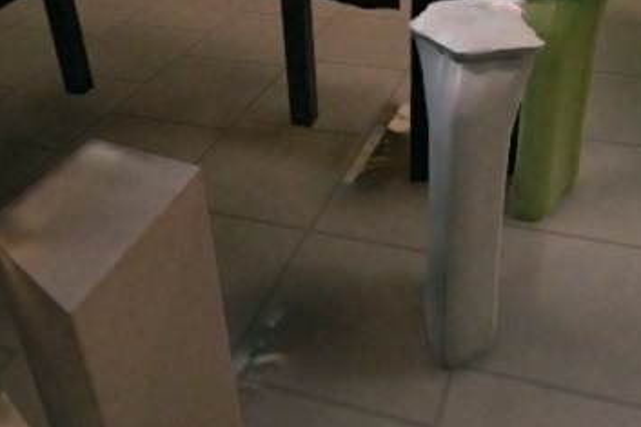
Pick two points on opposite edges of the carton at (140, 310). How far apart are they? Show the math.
Real size ≈ 18.8 cm
Endpoints: (16, 331), (221, 298)
Size in the image = √((221 - 16)² + (331 - 298)²) = 208 px
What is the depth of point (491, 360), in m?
1.065
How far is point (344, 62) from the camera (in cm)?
196.7
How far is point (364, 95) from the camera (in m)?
1.799
